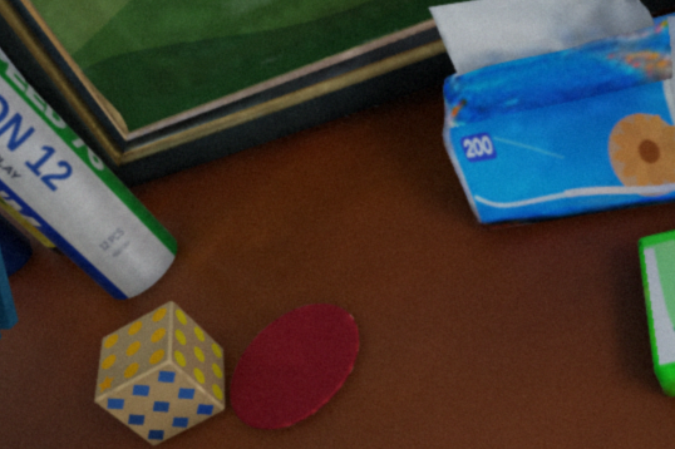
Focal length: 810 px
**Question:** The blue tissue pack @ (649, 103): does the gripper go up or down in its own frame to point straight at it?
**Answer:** It's down.

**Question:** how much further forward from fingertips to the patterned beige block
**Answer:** Approximately 12.6 in.

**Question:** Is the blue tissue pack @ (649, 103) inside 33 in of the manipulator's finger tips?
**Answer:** Yes

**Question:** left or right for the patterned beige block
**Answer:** Going by the photo, left.

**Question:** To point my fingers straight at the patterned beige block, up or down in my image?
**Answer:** Down.

